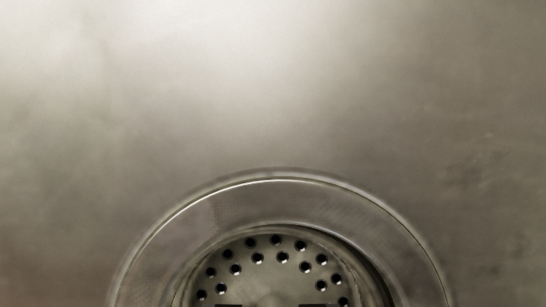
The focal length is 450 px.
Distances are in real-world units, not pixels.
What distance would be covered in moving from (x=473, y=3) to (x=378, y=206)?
70mm

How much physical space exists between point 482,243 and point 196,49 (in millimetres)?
112

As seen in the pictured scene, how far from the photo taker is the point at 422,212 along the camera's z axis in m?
0.147

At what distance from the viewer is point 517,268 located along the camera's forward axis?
15.0 cm

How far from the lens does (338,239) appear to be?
0.154 m

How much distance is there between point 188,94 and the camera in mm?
142

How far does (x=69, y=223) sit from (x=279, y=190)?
0.228ft

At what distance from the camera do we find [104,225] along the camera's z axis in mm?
146

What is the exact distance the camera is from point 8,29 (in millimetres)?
140

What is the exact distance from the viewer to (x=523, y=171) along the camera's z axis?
146mm

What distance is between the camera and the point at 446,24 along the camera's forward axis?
0.142m

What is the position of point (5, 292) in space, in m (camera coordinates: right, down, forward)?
(-0.090, 0.047, 0.149)

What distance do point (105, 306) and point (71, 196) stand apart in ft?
0.126

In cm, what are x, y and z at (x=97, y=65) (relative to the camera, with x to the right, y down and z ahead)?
(-5.5, -2.8, 14.1)

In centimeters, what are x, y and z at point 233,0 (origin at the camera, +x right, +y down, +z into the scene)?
(-1.2, -4.7, 14.0)

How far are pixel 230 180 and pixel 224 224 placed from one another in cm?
1.5

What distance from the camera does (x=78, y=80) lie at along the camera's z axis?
142mm

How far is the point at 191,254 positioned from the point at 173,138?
3.9cm
